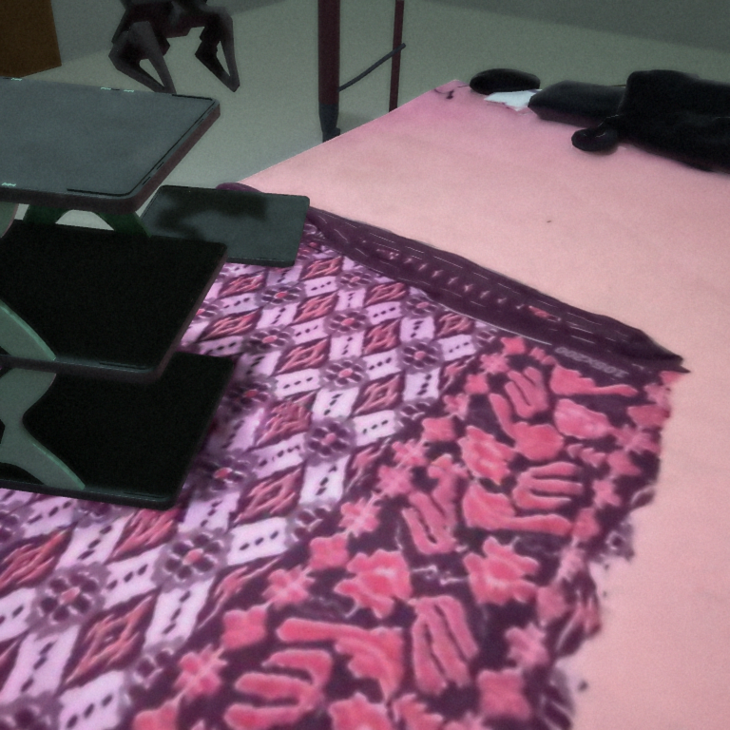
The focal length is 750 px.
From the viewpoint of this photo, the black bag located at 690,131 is 1.3 m away.
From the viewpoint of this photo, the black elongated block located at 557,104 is 1.5 m away.
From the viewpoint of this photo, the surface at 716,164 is 1.3 m away.
